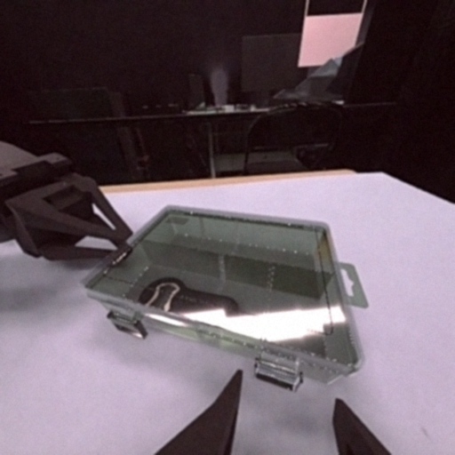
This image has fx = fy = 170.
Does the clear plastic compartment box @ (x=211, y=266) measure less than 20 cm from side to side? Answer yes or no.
yes

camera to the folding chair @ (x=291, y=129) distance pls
78.3 cm

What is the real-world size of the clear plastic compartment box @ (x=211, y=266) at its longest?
19.7 cm

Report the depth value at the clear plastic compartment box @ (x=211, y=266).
14.5 cm

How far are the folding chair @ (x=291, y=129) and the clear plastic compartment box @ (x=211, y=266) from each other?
84.8 cm

